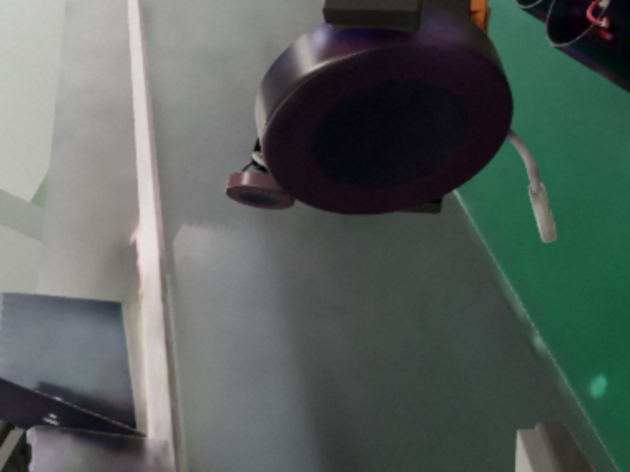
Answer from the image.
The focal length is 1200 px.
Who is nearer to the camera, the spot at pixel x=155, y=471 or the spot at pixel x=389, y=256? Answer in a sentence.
Of the spot at pixel x=155, y=471 and the spot at pixel x=389, y=256, the lower depth value goes to the spot at pixel x=389, y=256.
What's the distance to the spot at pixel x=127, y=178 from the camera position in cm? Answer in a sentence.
Measured from the camera, the spot at pixel x=127, y=178 is 178.0 cm away.
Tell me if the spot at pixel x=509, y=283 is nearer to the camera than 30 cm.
Nope
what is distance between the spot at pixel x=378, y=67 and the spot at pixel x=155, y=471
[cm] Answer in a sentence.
Measured in 3D, the distance from the spot at pixel x=378, y=67 to the spot at pixel x=155, y=471 is 87.2 cm.
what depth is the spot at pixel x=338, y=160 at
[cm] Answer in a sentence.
The camera is separated from the spot at pixel x=338, y=160 by 28.9 cm.
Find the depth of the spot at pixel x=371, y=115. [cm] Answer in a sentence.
The distance from the camera to the spot at pixel x=371, y=115 is 28.1 cm.
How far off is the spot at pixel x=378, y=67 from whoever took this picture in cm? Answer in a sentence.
The spot at pixel x=378, y=67 is at a depth of 26.4 cm.
